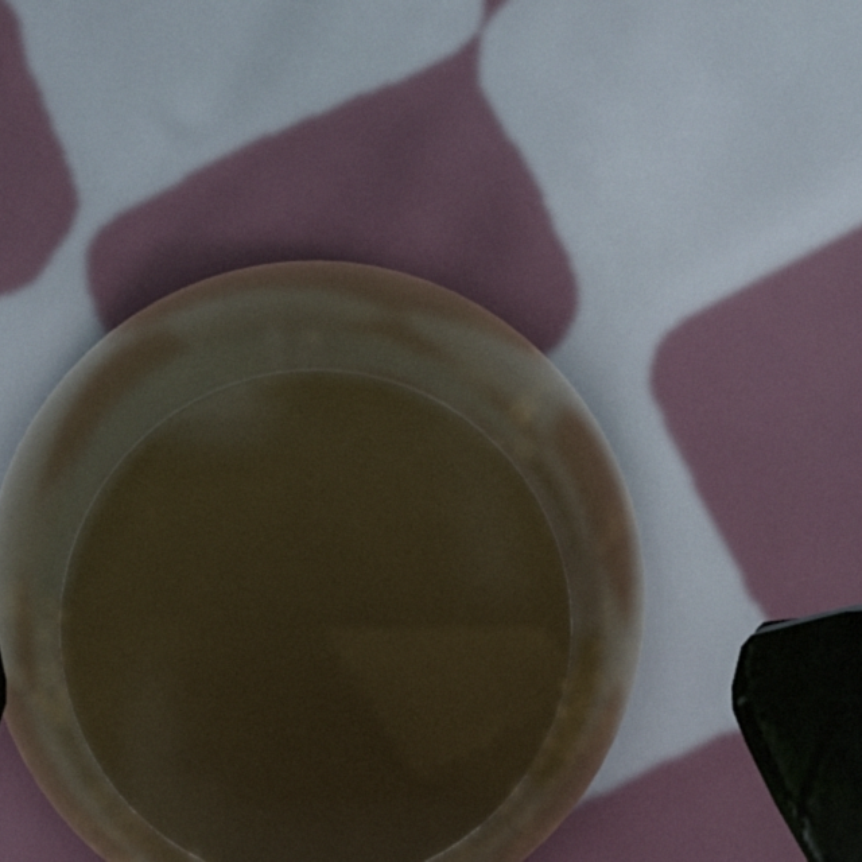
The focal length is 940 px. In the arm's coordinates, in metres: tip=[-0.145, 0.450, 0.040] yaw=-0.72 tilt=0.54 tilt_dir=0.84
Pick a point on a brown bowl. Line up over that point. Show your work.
Brown bowl: at (388, 513)
Where the gripper would land: (356, 598)
Offset right in the picture ≈ 0.005 m
Offset up in the picture ≈ 0.011 m
Picture right, in the arm's axes = (cos(yaw), sin(yaw)) = (cos(-0.72), sin(-0.72)) = (0.752, -0.659)
Picture up, in the arm's axes = (-sin(yaw), cos(yaw)) = (0.659, 0.752)
Move = offset right · picture right + offset up · picture up = 0.005 · (0.752, -0.659) + 0.011 · (0.659, 0.752) = (0.011, 0.005) m
Target = tip + move = (-0.145, 0.450) + (0.011, 0.005) = (-0.134, 0.455) m
Length of the move = √(0.011² + 0.005²) = 0.012 m
Lined up before moving (within 0.02 m)? 0.012 < 0.02, so yes
